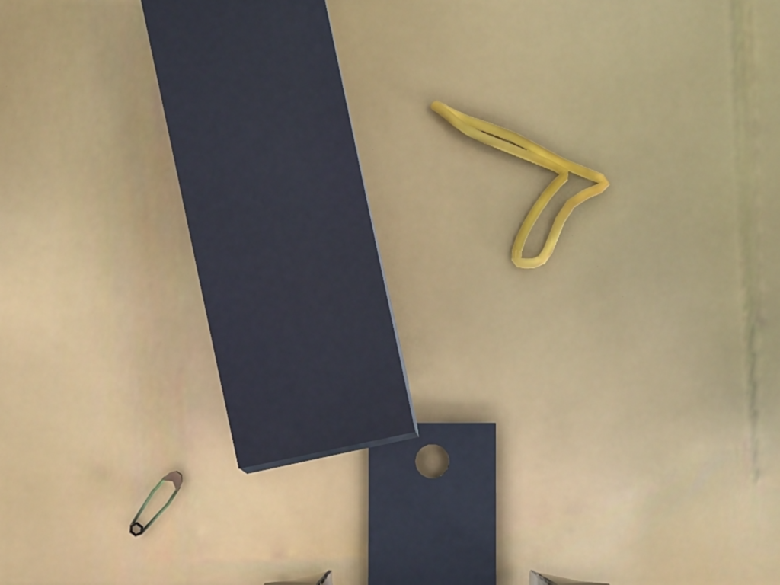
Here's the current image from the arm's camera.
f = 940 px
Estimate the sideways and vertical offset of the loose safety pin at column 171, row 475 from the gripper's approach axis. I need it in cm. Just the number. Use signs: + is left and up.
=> [+6.4, +2.4]
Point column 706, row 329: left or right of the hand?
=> right
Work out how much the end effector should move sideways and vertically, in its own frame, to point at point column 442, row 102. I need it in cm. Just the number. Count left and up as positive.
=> [-0.3, +11.7]
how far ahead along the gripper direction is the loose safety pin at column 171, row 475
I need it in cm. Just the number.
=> 0.7
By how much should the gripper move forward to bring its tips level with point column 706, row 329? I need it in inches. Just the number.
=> 0.3
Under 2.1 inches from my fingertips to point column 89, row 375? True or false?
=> false
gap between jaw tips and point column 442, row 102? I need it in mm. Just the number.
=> 117
